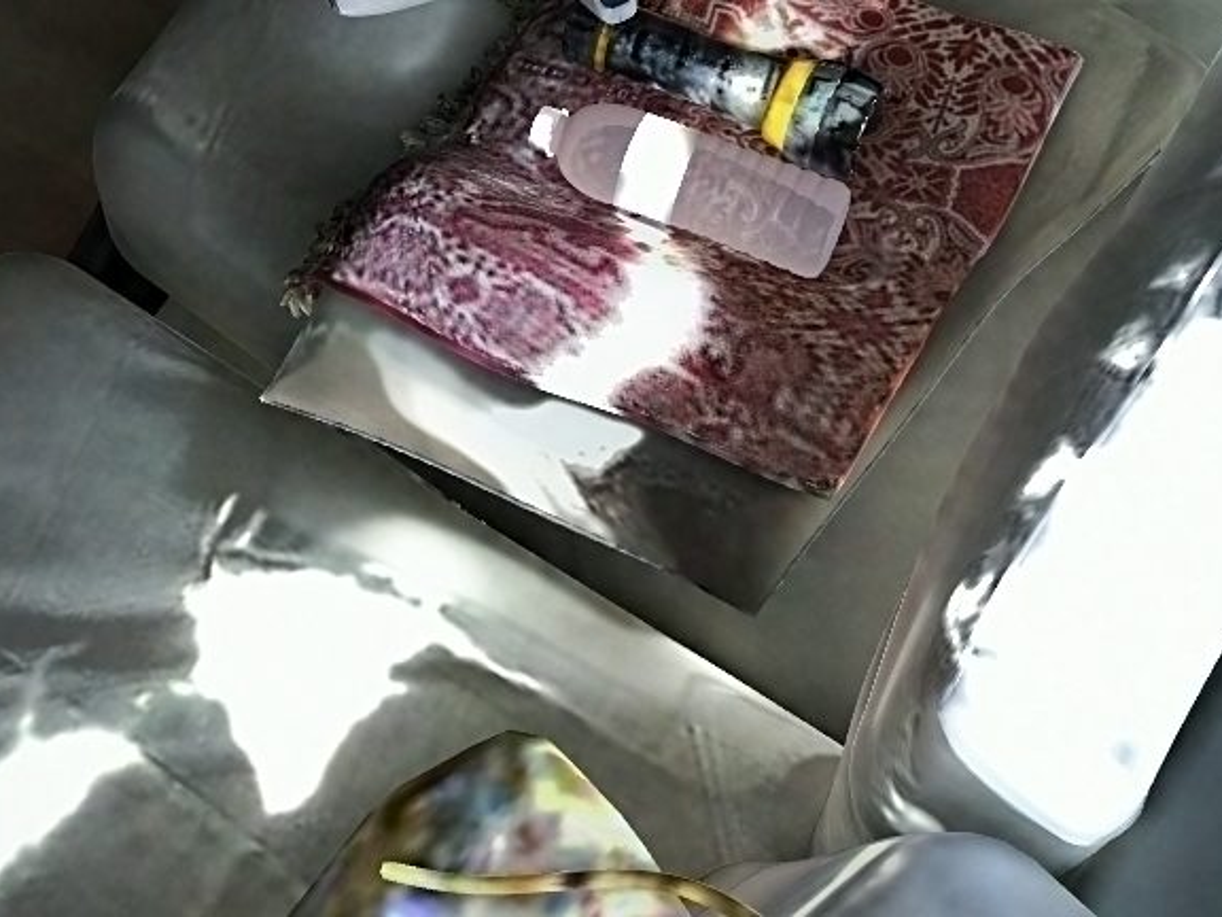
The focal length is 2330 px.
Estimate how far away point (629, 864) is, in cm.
97.5
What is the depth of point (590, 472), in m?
1.33
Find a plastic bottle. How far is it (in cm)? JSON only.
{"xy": [641, 147], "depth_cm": 140.7}
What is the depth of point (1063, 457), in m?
1.06
